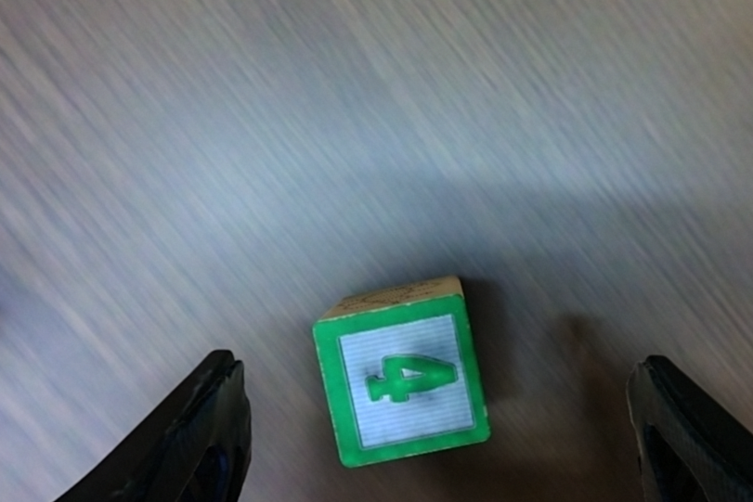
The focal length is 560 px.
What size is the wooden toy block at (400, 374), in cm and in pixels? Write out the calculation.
Actual size ≈ 3.6 cm
Endpoints: (383, 289), (417, 454)
Apparent size = sqrt((417 - 383)^2 + (454 - 289)^2) = 168 px
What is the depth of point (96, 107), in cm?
13.5
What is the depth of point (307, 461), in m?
0.139
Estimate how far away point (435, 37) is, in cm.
13.4
